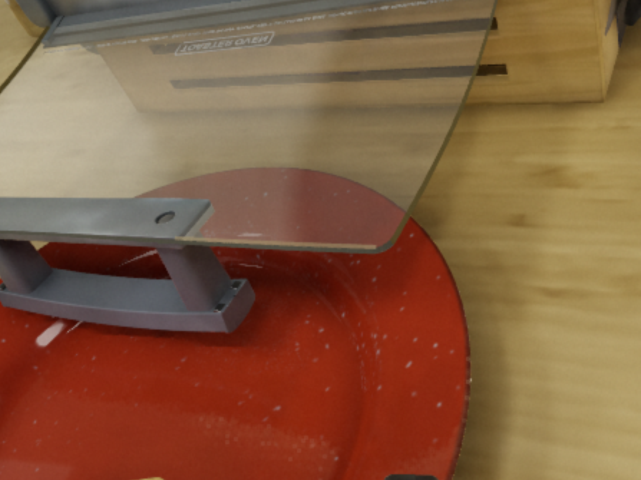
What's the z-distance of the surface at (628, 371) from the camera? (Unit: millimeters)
Estimated at 228 mm.

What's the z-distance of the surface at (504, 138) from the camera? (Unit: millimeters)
Estimated at 334 mm.

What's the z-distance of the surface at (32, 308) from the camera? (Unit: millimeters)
Estimated at 329 mm.

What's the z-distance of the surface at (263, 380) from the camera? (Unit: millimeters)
Estimated at 281 mm.

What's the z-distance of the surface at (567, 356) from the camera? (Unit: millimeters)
Estimated at 241 mm.

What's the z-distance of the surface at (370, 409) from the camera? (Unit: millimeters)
Estimated at 241 mm.

